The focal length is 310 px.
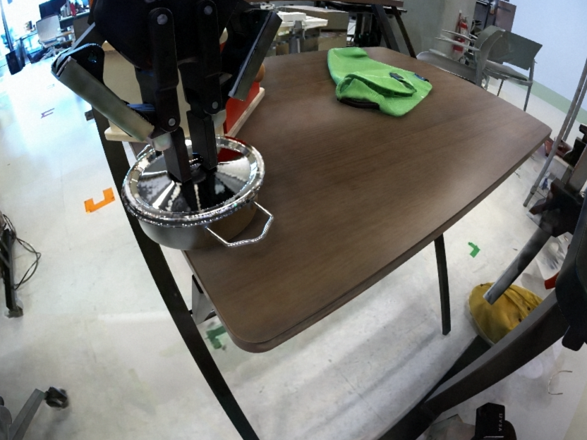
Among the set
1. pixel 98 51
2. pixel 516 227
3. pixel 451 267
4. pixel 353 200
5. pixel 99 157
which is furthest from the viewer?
pixel 99 157

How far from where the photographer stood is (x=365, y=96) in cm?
35.7

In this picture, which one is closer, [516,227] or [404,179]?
[404,179]

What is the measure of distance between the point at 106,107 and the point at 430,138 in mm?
320

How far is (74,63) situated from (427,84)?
1.635 feet

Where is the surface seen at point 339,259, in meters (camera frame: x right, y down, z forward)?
(0.029, 0.025, 0.196)

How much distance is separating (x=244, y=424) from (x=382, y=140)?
22.83 inches

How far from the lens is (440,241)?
79.3 cm

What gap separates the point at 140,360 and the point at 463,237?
1.291 meters

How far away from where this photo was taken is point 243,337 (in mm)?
154

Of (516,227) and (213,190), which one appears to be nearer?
(213,190)

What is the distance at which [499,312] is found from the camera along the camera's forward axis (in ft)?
2.745

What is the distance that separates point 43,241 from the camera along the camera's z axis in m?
1.043

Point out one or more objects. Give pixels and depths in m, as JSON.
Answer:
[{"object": "green cloth", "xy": [355, 80], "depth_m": 0.360}, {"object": "silver pot", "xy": [184, 232], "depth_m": 0.178}]

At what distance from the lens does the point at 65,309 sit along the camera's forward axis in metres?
0.840

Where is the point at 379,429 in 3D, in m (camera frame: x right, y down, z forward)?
(0.233, 0.548, 0.674)

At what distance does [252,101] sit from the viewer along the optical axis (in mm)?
342

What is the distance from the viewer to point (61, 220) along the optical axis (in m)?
1.142
